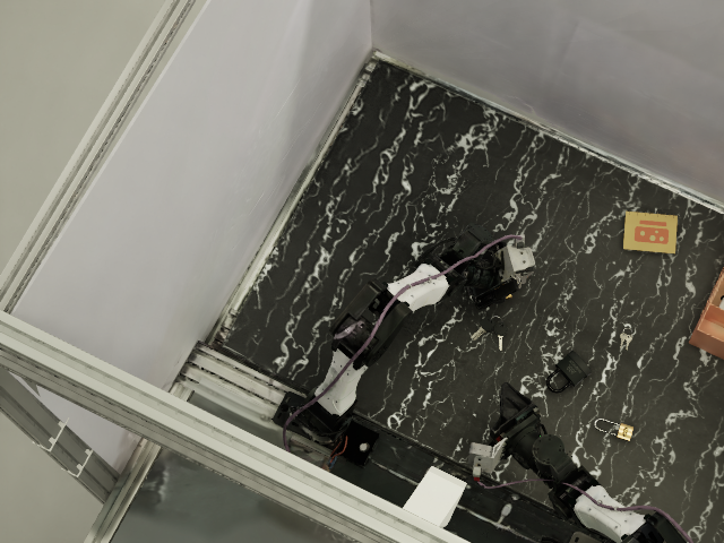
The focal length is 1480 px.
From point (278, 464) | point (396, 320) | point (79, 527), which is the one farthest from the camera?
point (79, 527)

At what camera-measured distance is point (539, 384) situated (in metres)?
2.905

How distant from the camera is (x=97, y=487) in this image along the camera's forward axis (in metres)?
2.813

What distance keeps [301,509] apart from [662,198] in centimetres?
140.9

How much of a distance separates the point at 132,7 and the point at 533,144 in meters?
1.458

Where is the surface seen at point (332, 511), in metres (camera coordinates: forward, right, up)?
(1.864, -0.038, -0.302)

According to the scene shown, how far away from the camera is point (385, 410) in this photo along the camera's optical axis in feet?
9.497

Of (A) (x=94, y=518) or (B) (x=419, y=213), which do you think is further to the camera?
(A) (x=94, y=518)

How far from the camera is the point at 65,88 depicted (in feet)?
13.033

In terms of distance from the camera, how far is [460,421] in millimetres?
2884

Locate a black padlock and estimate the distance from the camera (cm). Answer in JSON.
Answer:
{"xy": [574, 370], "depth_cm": 288.8}

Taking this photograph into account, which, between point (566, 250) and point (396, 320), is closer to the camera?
point (396, 320)

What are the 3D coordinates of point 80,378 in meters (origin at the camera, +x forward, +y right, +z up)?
(1.899, -0.360, -0.137)

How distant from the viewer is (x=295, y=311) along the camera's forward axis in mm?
2963

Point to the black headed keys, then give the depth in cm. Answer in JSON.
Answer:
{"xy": [494, 326], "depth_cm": 293.7}

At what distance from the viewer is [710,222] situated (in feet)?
9.857

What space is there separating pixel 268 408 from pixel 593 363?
0.643 m

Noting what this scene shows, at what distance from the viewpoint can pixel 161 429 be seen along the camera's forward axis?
6.317ft

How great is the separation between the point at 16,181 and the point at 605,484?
184.5cm
